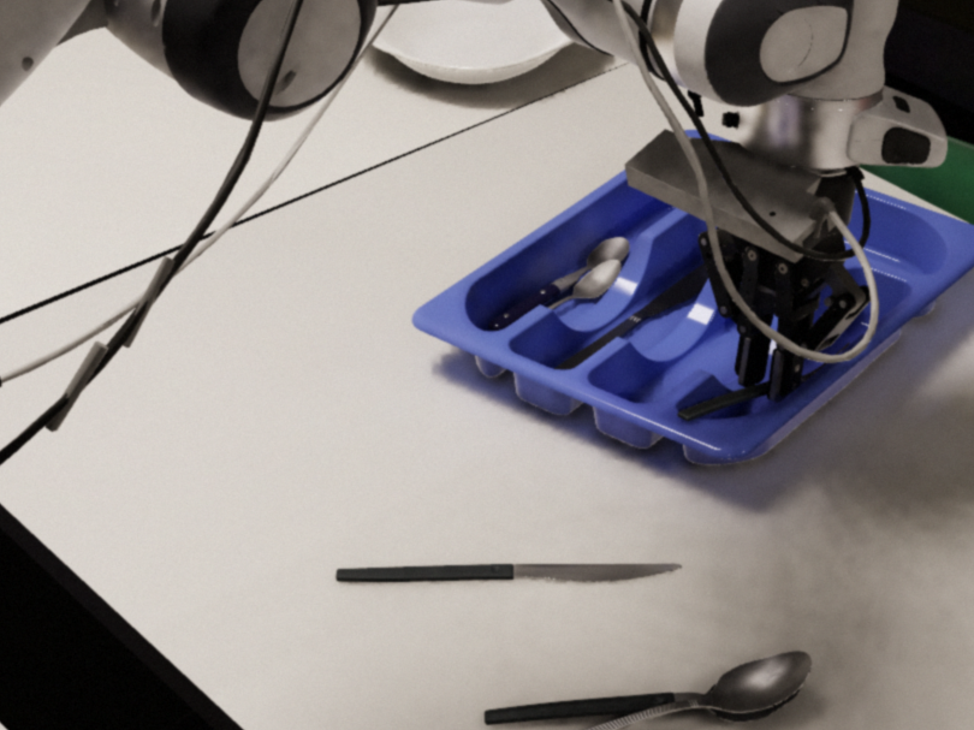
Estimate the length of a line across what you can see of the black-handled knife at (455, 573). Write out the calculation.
Physical size ≈ 21.1 cm
Endpoints: (335, 574), (669, 572)
Size in the image = √((669 - 335)² + (574 - 572)²) = 334 px
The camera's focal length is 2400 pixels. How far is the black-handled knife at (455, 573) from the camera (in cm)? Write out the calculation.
Depth = focal length × physical size / size in the image = 2400 × 21.1 / 334 = 151.6 cm
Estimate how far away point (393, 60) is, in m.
2.095
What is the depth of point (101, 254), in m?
1.851
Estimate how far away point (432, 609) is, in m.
1.495
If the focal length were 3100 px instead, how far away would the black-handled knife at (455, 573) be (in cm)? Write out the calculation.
Depth = focal length × physical size / size in the image = 3100 × 21.1 / 334 = 195.8 cm
